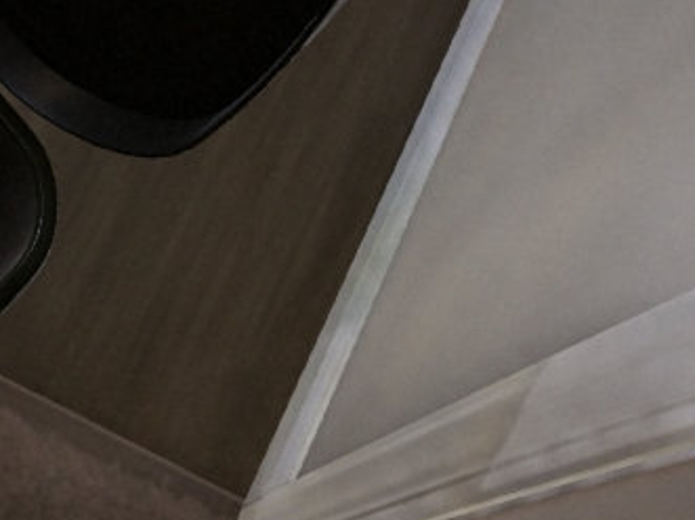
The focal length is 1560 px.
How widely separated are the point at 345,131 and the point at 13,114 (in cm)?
71.6

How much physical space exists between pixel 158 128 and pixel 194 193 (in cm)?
65.2

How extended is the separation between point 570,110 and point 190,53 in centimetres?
39.5

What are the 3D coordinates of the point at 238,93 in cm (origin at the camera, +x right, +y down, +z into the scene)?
(-3.7, -5.7, 53.1)

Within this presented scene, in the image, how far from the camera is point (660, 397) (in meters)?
0.559

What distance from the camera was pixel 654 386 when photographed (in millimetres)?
567

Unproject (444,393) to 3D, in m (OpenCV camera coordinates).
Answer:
(0.052, 0.071, 0.841)

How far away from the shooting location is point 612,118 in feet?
2.643

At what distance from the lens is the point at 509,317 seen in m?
0.799

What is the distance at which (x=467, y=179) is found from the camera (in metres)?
1.044

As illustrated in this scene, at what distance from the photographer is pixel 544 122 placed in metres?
0.928

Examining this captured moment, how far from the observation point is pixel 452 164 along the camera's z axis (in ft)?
3.644

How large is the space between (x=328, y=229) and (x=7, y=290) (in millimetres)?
707

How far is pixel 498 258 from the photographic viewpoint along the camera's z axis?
873 millimetres

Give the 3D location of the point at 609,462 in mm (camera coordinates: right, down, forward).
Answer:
(98, 76, 587)

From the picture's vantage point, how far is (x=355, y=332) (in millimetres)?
1122

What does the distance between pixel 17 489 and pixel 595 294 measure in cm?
55.0
